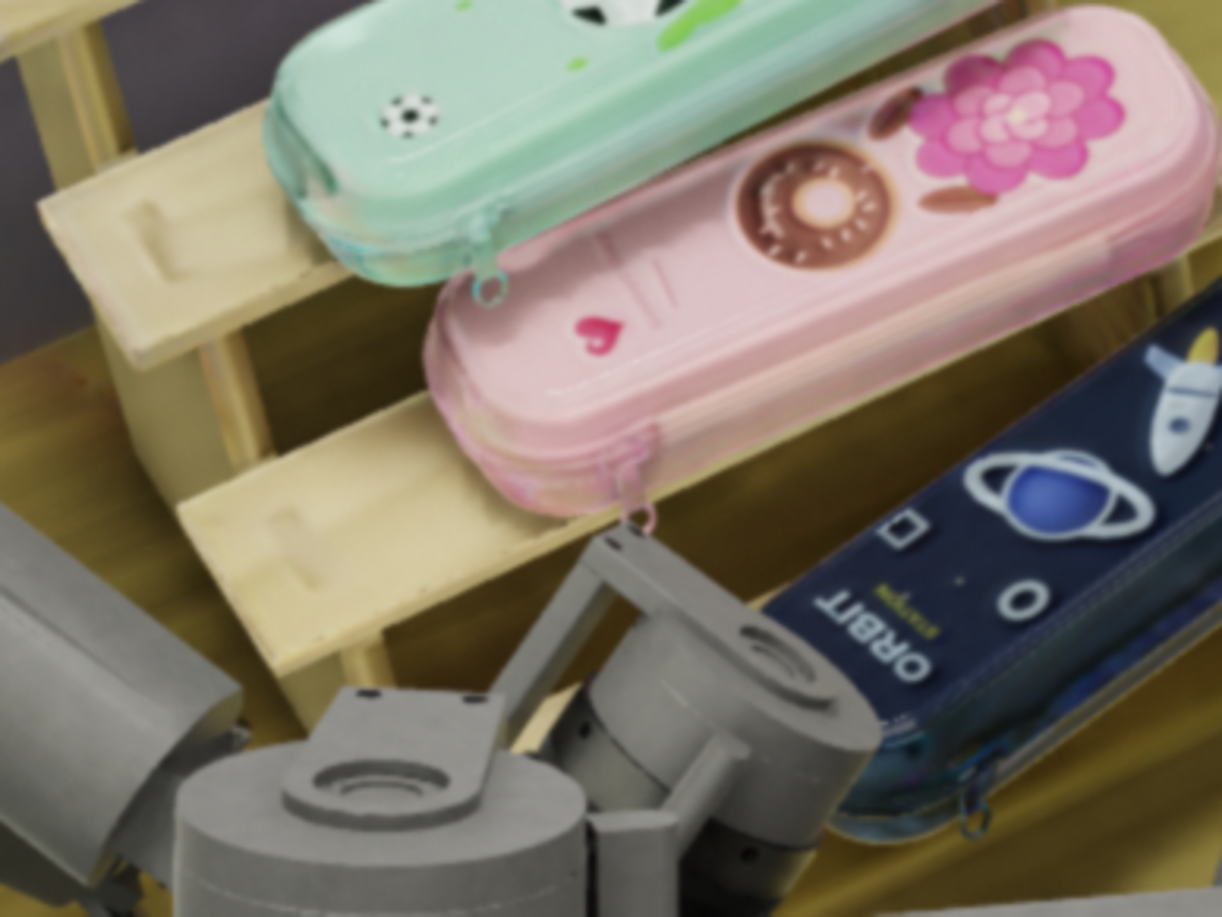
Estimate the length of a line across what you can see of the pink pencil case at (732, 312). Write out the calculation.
Physical size ~ 21.8 cm
Edge pixels: (463, 447), (1196, 81)
Size in pixels = sqrt((1196 - 463)**2 + (447 - 81)**2) = 819 px
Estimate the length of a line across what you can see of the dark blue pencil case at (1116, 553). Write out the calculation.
Physical size ~ 7.6 cm
Edge pixels: (1019, 419), (1186, 651)
Size in pixels = sqrt((1186 - 1019)**2 + (651 - 419)**2) = 286 px
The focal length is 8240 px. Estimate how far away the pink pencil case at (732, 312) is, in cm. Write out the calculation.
Distance from the camera = focal length * physical size / size in pixels = 8240 * 21.8 / 819 = 219.3 cm
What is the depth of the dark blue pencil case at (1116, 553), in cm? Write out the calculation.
Distance from the camera = focal length * physical size / size in pixels = 8240 * 7.6 / 286 = 219.0 cm
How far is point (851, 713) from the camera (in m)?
1.849
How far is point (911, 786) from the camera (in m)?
2.135
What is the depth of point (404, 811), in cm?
146.0
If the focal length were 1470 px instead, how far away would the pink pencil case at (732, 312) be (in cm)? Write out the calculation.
Distance from the camera = focal length * physical size / size in pixels = 1470 * 21.8 / 819 = 39.1 cm
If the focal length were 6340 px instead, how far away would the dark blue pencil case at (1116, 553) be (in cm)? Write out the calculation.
Distance from the camera = focal length * physical size / size in pixels = 6340 * 7.6 / 286 = 168.5 cm
